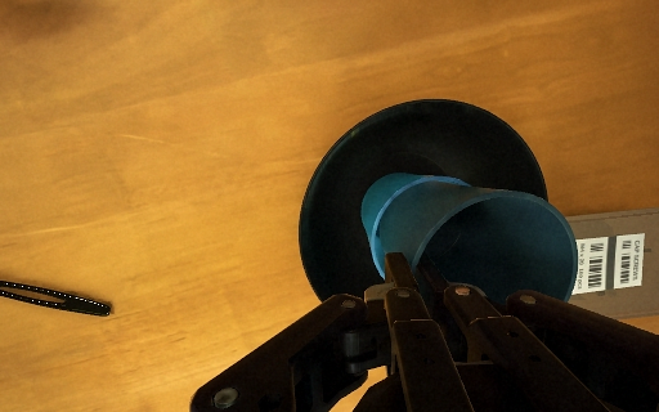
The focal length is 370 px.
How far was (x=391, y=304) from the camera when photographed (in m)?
0.114

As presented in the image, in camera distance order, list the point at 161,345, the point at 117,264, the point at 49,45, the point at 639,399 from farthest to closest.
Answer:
1. the point at 161,345
2. the point at 117,264
3. the point at 49,45
4. the point at 639,399

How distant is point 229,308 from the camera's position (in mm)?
315

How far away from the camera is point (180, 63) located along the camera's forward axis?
26.7 centimetres

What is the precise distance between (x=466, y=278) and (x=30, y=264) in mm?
321

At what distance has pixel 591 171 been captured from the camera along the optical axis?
0.323m

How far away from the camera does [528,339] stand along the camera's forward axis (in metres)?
0.089

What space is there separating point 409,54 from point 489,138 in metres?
0.088

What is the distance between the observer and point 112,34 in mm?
258

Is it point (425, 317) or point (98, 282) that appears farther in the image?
point (98, 282)

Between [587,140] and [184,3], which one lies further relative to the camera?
[587,140]

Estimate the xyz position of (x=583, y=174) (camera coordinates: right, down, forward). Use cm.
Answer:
(22.1, -2.7, 32.3)

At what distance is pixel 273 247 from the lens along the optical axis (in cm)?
30.7

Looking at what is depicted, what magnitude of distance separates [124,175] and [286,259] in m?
0.140

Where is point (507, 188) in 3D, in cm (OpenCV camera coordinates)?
(13.5, -1.3, 28.0)

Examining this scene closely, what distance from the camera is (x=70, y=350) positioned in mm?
307

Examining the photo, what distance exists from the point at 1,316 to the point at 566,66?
0.494m
